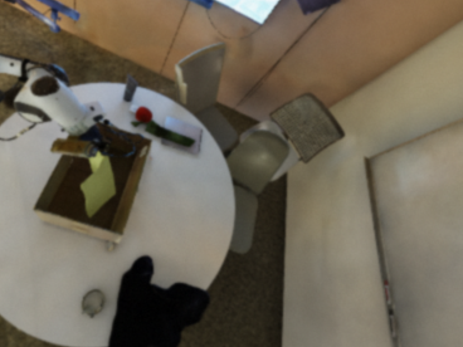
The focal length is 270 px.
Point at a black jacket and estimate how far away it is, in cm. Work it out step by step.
Location: (145, 319)
Edge pixels: (117, 297), (181, 336)
Size in pixels = sqrt((181 - 117)**2 + (336 - 297)**2) = 75 px
Actual size ~ 32.6 cm
Distance from the camera = focal length * actual size / size in pixels = 270 * 32.6 / 75 = 117.4 cm
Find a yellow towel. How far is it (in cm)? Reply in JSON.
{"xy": [96, 187], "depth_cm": 101.8}
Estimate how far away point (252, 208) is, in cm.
197.1
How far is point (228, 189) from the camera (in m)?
1.670
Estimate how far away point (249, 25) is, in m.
2.074
